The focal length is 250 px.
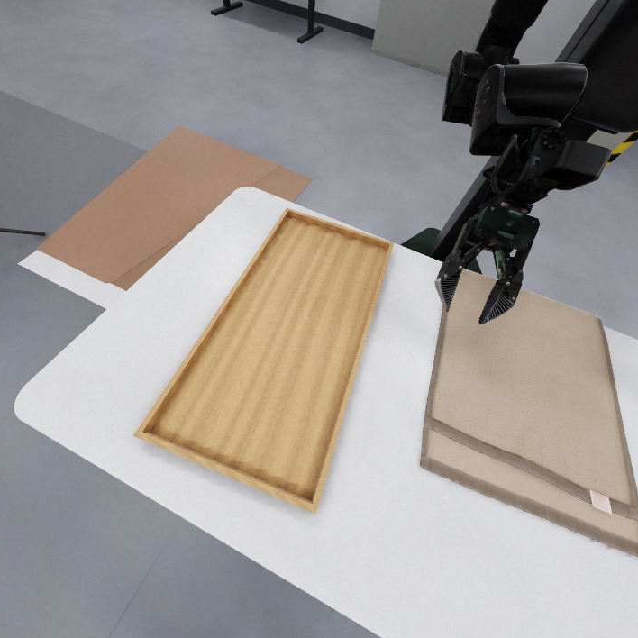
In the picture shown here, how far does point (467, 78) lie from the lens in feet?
1.540

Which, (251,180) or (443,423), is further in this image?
(251,180)

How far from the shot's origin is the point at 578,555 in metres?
0.339

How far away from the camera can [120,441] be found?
0.361 meters

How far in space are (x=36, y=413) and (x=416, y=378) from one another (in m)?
0.576

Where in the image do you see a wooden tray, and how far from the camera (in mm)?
(288, 350), 429 mm

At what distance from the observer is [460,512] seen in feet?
1.153

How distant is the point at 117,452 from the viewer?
13.95 inches

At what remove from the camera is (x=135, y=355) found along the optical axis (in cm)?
41.4

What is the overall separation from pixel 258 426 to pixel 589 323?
2.272 feet

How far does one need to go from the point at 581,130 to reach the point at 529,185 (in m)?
0.522

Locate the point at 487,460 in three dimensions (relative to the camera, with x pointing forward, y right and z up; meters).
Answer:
(0.379, 0.258, -0.214)

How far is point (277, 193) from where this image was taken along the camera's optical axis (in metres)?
1.753

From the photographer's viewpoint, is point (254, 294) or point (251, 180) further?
point (251, 180)

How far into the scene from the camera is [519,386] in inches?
17.08

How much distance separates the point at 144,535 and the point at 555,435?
50.19 inches

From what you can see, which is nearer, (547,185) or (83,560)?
(547,185)

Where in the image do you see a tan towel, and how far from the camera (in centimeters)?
[525,383], 43.7 centimeters

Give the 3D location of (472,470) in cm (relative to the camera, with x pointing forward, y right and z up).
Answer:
(37.2, 23.0, -22.4)
